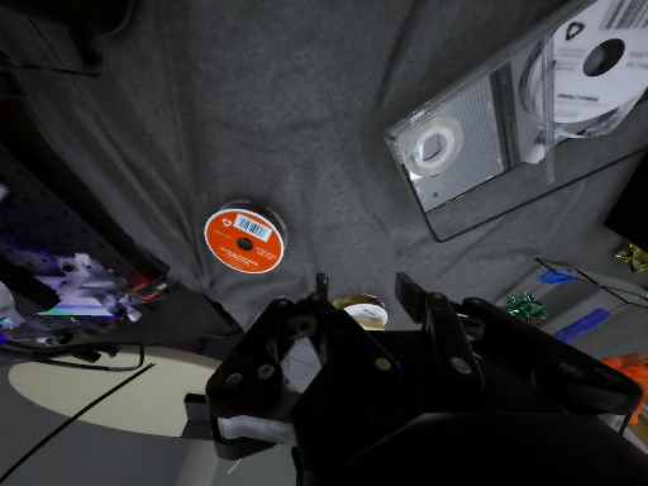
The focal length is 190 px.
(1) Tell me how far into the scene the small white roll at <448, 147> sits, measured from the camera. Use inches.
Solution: It's roughly 7.4 inches from the lens.
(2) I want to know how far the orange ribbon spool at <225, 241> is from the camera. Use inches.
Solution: Close to 9.7 inches.
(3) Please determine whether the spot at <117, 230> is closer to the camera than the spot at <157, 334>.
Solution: Yes.
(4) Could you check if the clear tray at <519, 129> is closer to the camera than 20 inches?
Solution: Yes.
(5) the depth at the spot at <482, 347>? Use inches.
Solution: Close to 4.2 inches.
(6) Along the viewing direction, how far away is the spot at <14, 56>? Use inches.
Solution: Approximately 6.1 inches.
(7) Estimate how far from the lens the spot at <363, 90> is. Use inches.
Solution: Roughly 7.0 inches.
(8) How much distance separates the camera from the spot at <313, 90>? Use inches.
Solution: 7.1 inches from the camera.
